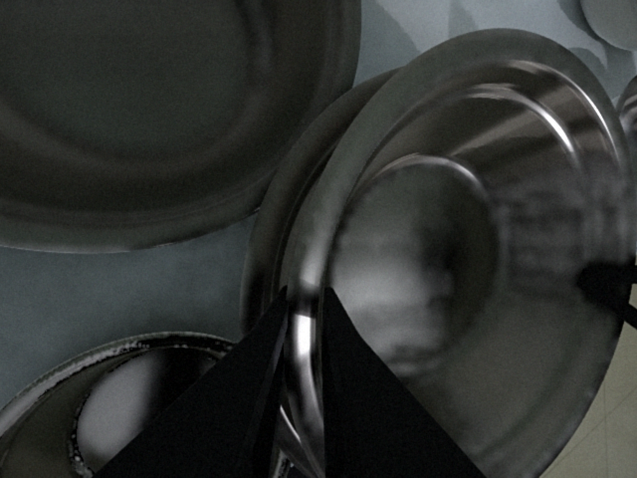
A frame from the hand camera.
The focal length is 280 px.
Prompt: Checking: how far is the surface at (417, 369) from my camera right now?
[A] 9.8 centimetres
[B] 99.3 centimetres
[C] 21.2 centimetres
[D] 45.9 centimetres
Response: C

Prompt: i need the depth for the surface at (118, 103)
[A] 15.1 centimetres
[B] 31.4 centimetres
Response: A

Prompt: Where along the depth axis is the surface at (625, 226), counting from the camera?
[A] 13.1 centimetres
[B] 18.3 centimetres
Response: B

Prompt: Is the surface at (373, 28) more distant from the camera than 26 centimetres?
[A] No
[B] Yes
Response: A

